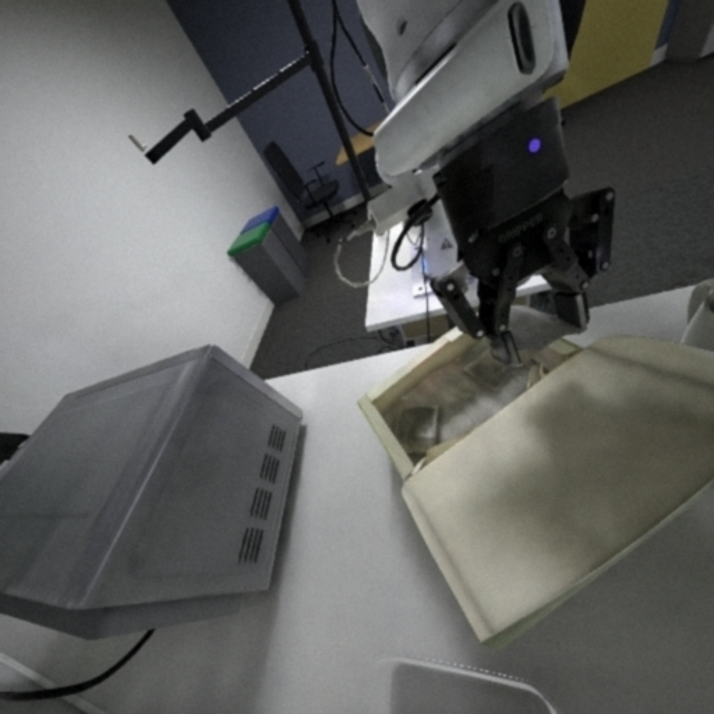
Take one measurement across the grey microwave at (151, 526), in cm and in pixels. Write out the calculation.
Physical span: about 32.6 cm
Opposite edges: (151, 364), (151, 628)
Span in pixels = 628 - 364 = 264 px
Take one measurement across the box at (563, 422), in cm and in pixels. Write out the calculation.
Physical span: about 27.4 cm
Opposite edges: (419, 531), (671, 341)
Span in pixels = sqrt((671 - 419)^2 + (531 - 341)^2) = 316 px
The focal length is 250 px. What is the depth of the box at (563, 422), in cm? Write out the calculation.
Depth = focal length * physical span / span in pixels = 250 * 27.4 / 316 = 21.7 cm
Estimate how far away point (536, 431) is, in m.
0.24
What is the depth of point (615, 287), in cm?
135.2
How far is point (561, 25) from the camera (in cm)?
12.5
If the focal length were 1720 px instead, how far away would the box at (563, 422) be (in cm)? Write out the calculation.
Depth = focal length * physical span / span in pixels = 1720 * 27.4 / 316 = 149.1 cm
